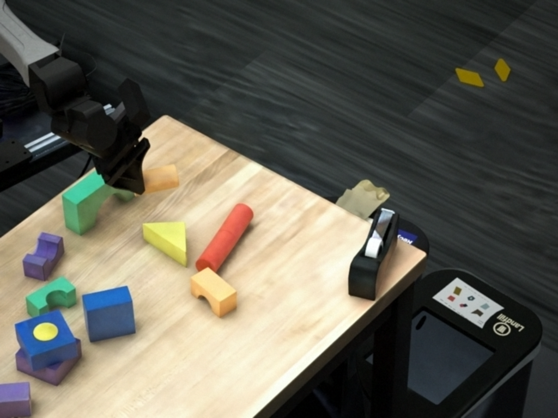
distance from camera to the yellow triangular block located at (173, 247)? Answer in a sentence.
The range from the camera to the yellow triangular block located at (173, 247) is 3.01 m.
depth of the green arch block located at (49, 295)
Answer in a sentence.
The green arch block located at (49, 295) lies at roughly 2.93 m from the camera.
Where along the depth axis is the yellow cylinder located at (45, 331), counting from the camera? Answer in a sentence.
From where the picture was taken, the yellow cylinder located at (45, 331) is about 2.81 m away.
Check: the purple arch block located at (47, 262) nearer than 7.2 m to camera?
Yep
